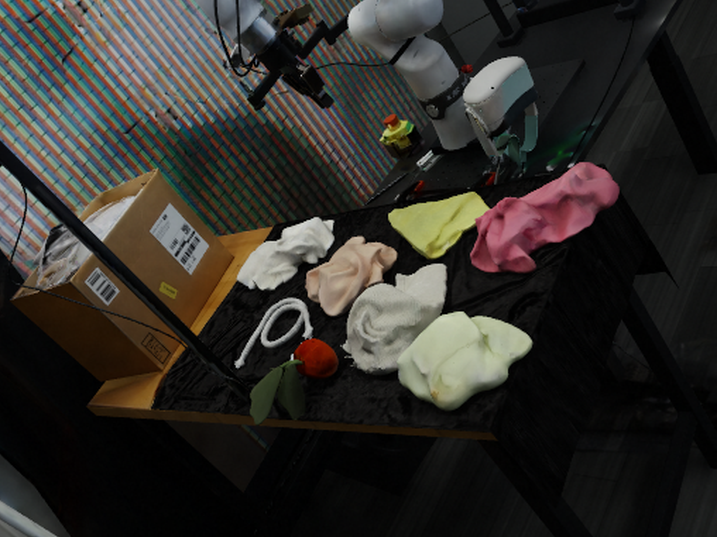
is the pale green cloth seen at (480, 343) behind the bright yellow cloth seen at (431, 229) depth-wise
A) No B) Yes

A) No

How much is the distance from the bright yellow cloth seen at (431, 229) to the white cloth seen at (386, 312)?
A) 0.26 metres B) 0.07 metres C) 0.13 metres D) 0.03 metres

A) 0.26 metres

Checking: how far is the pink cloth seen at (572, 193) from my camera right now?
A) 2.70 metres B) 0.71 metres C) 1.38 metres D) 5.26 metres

C) 1.38 metres

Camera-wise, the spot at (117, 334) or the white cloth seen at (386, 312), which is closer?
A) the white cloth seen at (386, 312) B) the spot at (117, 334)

A) the white cloth seen at (386, 312)

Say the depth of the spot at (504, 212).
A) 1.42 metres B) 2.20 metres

A) 1.42 metres

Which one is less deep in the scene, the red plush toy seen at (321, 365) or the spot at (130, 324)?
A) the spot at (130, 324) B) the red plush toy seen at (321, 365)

B) the red plush toy seen at (321, 365)

